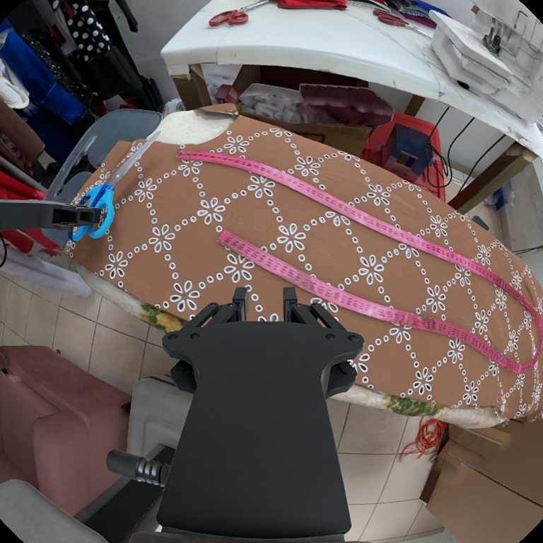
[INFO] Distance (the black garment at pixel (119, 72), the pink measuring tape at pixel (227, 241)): 925 millimeters
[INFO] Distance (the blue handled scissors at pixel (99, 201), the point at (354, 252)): 323 millimeters
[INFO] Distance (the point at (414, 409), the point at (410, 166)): 816 millimeters
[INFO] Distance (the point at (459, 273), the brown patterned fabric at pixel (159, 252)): 414 millimeters
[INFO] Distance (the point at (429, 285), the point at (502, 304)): 174 millimeters
